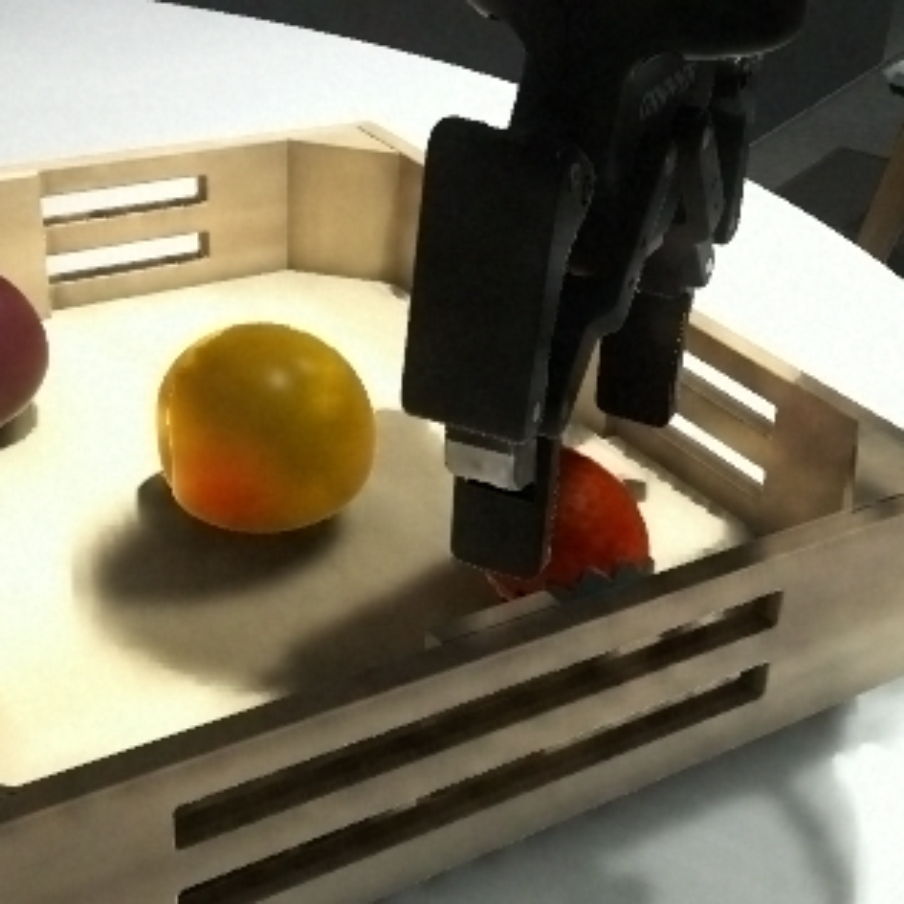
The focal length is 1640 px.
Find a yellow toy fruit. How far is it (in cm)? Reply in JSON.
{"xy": [262, 440], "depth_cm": 41.4}
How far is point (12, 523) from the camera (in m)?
0.436
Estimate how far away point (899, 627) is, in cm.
41.1
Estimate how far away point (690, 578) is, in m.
0.355
